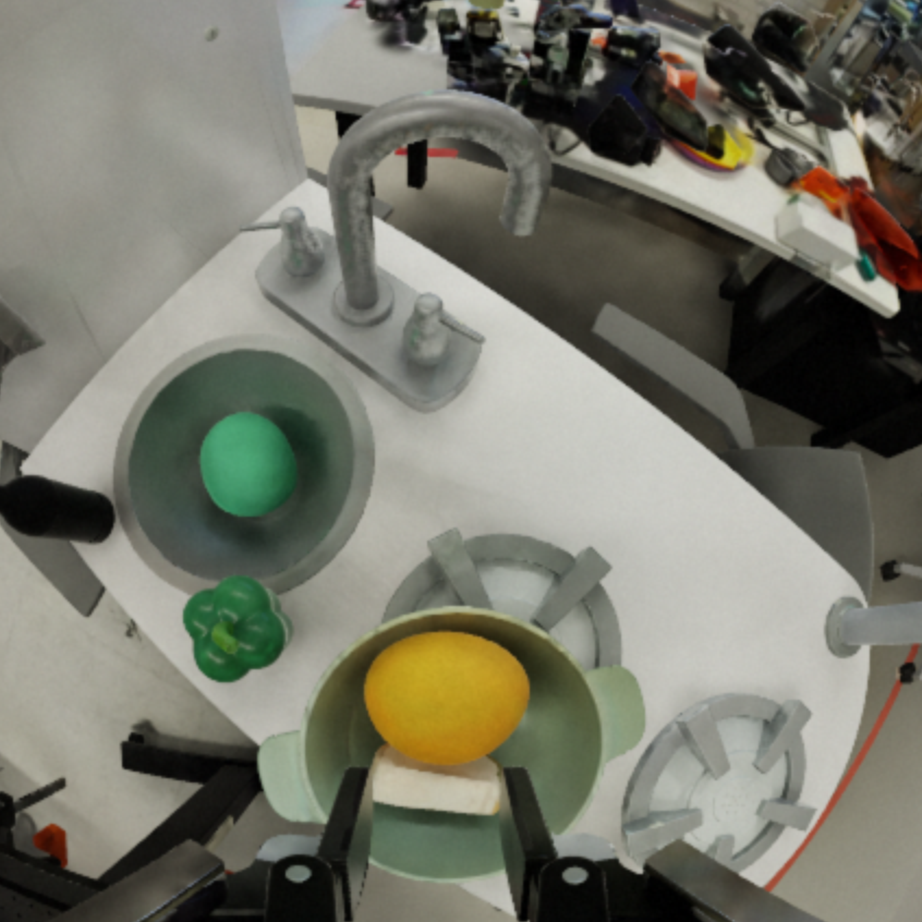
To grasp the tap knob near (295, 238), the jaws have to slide left.
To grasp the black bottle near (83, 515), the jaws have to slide left.
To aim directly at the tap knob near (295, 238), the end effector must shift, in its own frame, up.
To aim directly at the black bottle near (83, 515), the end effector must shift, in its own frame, up.
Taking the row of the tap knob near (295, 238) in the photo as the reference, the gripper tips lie below it.
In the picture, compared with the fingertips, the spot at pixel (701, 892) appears lower.
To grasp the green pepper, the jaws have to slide left.
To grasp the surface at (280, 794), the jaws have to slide left.
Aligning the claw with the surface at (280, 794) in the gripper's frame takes 6.1 cm left and 4.5 cm down.
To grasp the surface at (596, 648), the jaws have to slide right.
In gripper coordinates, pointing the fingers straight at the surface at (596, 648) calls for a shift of 8.7 cm right and 1.6 cm down.
